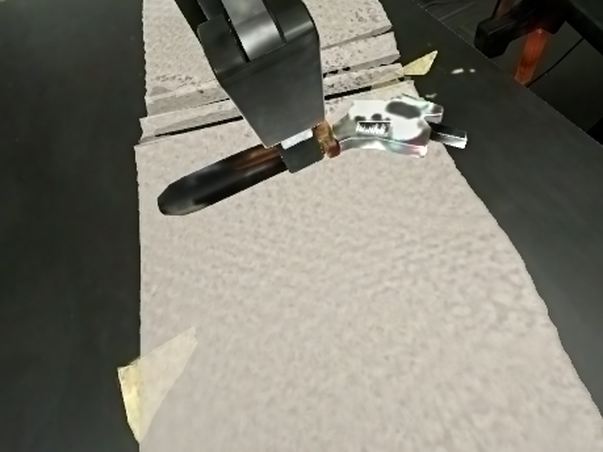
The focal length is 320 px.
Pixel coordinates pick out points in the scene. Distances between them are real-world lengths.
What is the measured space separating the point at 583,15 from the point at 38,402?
441 millimetres

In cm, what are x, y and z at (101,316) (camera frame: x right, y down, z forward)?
(-12.4, 5.1, 20.5)

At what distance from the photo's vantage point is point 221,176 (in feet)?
0.574

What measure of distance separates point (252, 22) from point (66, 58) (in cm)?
34.0

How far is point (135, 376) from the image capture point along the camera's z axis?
190mm

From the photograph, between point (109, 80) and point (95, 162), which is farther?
point (109, 80)

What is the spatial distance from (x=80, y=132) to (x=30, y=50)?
0.487 ft

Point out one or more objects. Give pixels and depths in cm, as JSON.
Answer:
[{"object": "clamp", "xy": [489, 40], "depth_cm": 28.5}]

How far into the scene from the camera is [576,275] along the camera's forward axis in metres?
0.176

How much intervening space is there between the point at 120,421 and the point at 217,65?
0.195m

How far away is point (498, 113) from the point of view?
21.4 centimetres

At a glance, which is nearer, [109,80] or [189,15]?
[189,15]

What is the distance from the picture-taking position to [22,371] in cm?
20.0

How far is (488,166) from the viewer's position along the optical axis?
202 mm

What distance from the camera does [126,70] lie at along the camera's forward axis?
0.916 feet

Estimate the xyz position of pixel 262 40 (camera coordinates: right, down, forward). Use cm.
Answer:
(-1.0, -4.5, 7.1)

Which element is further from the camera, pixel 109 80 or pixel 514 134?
pixel 109 80

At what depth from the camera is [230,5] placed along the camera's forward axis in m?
0.072
